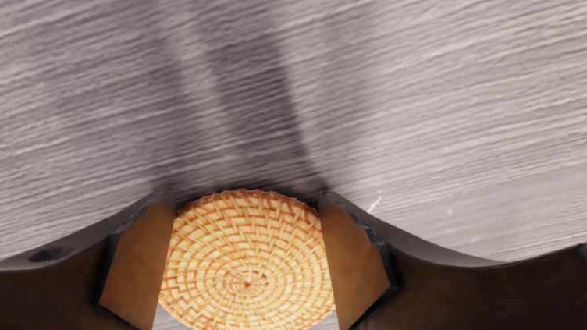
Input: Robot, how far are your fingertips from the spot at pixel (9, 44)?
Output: Measured at the fingertips, my distance to the spot at pixel (9, 44) is 10.1 centimetres.
